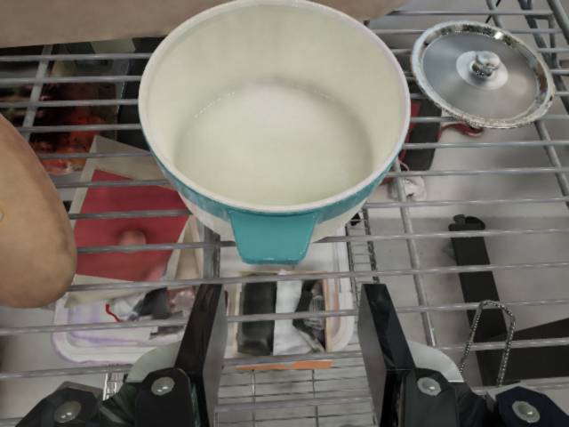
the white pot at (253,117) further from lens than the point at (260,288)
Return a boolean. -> false
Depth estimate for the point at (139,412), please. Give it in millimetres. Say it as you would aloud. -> eighty-one millimetres
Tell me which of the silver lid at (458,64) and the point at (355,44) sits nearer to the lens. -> the point at (355,44)
